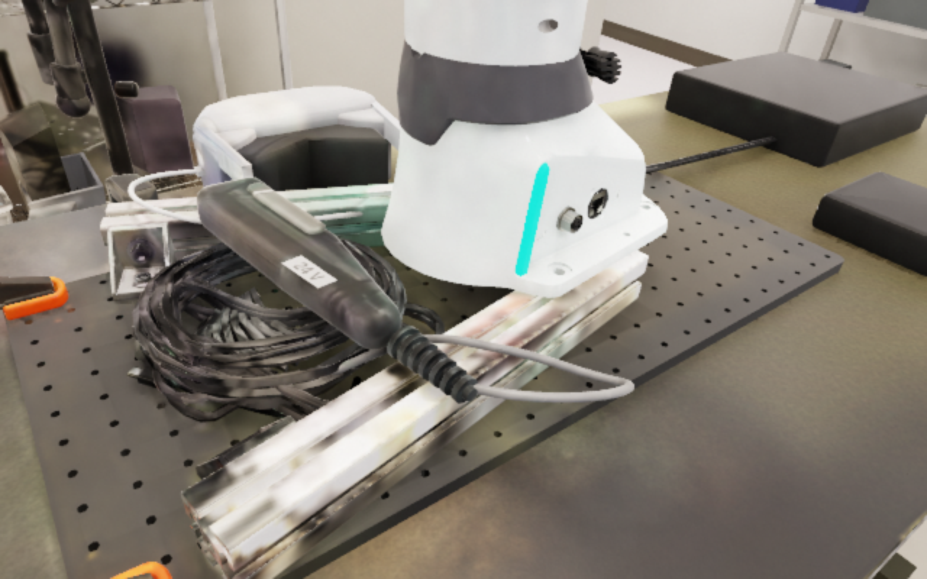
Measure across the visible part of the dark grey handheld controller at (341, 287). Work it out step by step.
Physical size ≈ 3.9 cm
Edges: (320, 315), (360, 265)
Size in the image = sqrt((360 - 320)^2 + (315 - 265)^2) = 64 px
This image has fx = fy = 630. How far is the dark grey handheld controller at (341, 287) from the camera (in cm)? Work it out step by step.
Distance from the camera = focal length * physical size / size in the image = 630 * 3.9 / 64 = 38.4 cm
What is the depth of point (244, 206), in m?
0.42
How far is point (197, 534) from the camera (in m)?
0.28
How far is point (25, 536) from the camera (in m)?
0.31
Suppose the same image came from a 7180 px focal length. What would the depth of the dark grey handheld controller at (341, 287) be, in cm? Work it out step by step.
Distance from the camera = focal length * physical size / size in the image = 7180 * 3.9 / 64 = 437.5 cm
